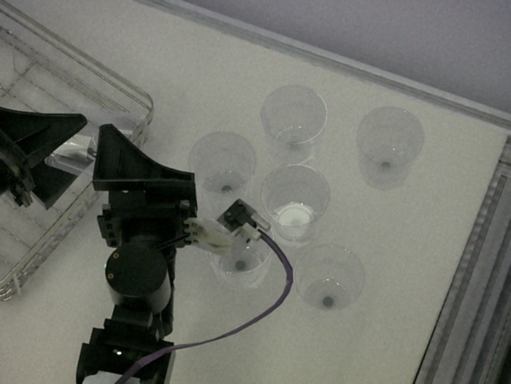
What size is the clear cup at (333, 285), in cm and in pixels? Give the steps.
Physical size ≈ 8.1 cm
Edges: (294, 285), (364, 285)
Size in pixels = 364 - 294 = 70 px
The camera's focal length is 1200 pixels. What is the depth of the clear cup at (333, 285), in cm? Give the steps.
Depth = focal length * physical size / size in pixels = 1200 * 8.1 / 70 = 138.9 cm
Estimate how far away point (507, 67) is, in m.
1.494
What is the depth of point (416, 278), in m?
1.471
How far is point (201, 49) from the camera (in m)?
1.615
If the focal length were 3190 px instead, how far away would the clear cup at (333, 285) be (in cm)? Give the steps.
Depth = focal length * physical size / size in pixels = 3190 * 8.1 / 70 = 369.1 cm
